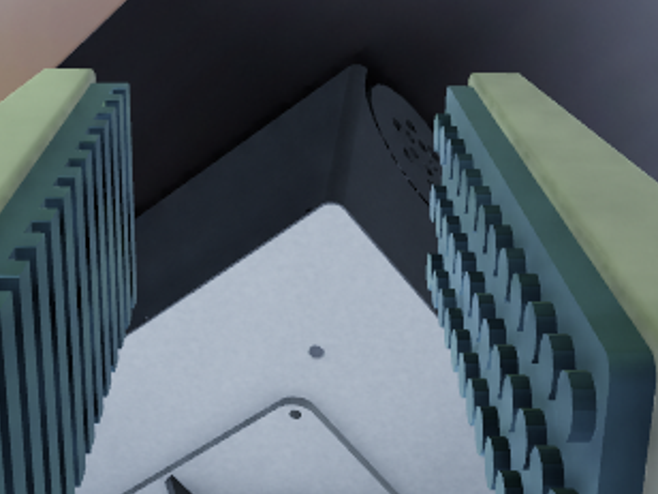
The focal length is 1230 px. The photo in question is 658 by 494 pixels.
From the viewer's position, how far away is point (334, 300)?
0.85m

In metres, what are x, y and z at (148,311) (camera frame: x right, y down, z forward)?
(-0.130, 0.046, 0.884)

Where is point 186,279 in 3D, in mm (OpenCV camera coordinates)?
(-102, 23, 880)

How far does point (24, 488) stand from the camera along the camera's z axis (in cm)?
6.0

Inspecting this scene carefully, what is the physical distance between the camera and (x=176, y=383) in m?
0.90

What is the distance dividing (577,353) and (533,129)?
3.1cm

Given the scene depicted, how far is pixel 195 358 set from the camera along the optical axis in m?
0.88

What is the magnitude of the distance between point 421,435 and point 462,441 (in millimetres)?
30

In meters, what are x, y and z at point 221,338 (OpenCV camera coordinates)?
(-0.077, 0.065, 0.872)

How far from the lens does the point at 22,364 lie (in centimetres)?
6.0

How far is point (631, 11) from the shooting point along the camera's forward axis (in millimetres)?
1029

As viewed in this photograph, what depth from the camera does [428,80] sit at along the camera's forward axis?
1075mm

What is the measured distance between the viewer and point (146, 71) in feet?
3.59

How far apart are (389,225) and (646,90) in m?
0.33

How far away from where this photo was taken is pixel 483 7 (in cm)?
103.8
